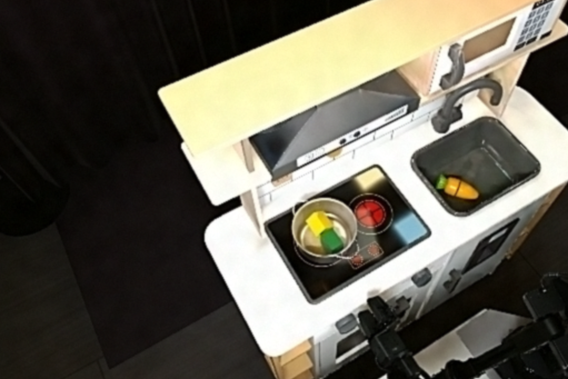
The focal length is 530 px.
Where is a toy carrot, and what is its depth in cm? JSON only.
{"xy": [467, 192], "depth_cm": 113.5}
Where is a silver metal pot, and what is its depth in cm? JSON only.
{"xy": [307, 248], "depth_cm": 102.8}
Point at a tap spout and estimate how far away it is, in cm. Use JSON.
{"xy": [448, 108], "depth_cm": 111.6}
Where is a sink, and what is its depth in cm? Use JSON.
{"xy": [486, 151], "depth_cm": 122.6}
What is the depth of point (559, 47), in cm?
208.4
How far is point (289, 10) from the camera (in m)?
1.826
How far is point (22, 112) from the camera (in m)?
1.490
